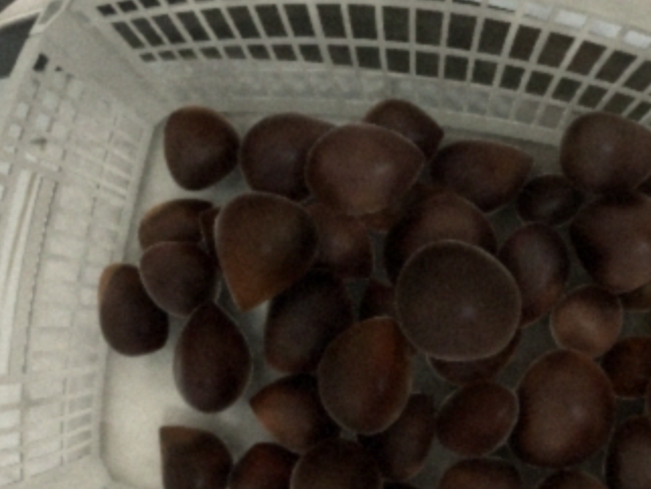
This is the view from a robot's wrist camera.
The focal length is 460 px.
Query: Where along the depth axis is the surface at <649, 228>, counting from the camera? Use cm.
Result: From the viewpoint of this photo, the surface at <649, 228> is 18.5 centimetres away.
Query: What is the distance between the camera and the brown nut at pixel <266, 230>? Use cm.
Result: Seen from the camera, the brown nut at pixel <266, 230> lies at a depth of 20.3 centimetres.
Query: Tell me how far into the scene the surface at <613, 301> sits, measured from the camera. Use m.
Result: From the viewpoint of this photo, the surface at <613, 301> is 0.212 metres away.
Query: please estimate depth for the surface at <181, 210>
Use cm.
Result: From where the picture was taken, the surface at <181, 210> is about 27.6 centimetres away.
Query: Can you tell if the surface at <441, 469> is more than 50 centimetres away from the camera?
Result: no
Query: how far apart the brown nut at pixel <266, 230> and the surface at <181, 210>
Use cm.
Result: The brown nut at pixel <266, 230> and the surface at <181, 210> sit about 9.8 centimetres from each other.
